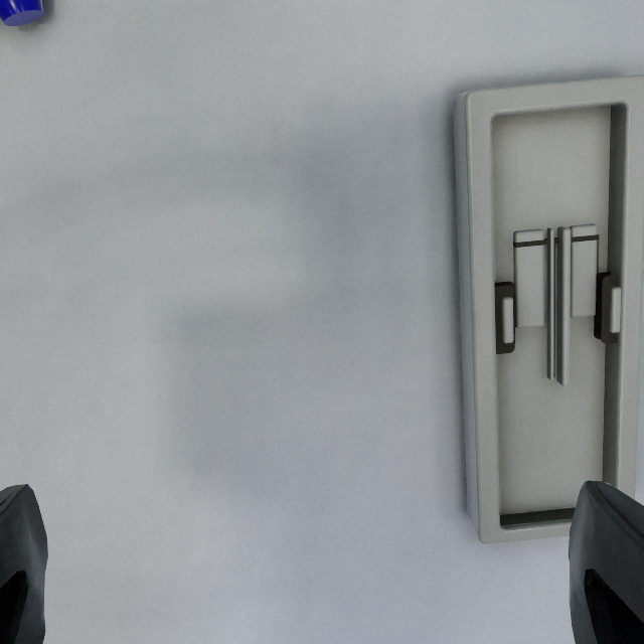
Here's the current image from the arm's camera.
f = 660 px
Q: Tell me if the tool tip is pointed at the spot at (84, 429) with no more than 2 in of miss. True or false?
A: false
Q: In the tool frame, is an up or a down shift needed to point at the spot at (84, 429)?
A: down
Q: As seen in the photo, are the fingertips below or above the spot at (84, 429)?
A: below
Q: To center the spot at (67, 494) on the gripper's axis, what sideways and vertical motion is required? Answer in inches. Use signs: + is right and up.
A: [-3.7, -4.1]
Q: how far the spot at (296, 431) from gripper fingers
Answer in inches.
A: 5.9
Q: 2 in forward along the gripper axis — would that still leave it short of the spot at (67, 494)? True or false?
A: true
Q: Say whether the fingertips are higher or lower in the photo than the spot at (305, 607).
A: higher
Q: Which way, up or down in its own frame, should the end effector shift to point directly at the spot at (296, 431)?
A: down
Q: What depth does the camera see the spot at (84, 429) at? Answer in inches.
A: 9.6
